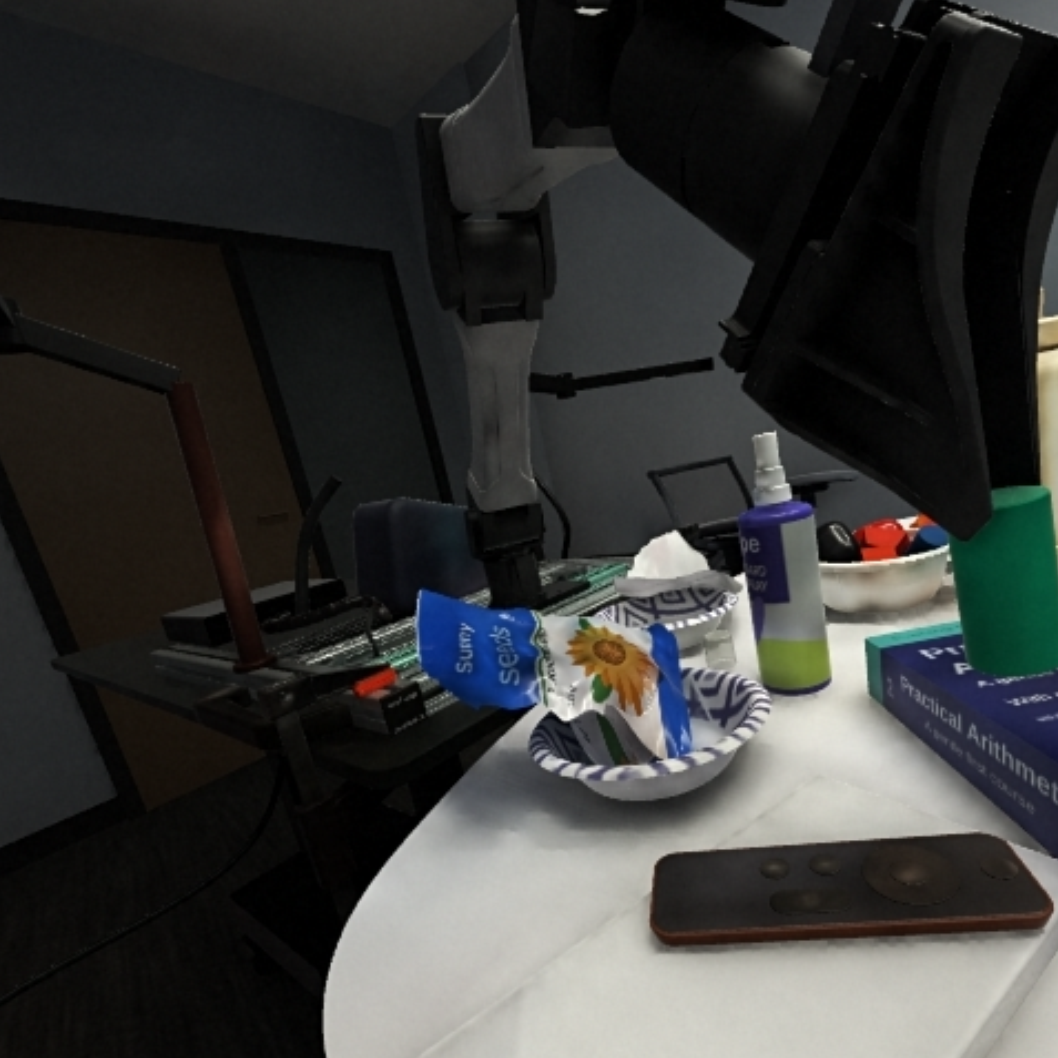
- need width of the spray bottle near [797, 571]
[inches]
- roughly 2.0 inches
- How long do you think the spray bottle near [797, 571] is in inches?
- Looks like 5.5 inches.
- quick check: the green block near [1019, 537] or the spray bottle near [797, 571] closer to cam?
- the green block
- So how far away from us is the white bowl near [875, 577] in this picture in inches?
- Depth: 21.3 inches.
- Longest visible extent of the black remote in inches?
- Probably 5.4 inches.
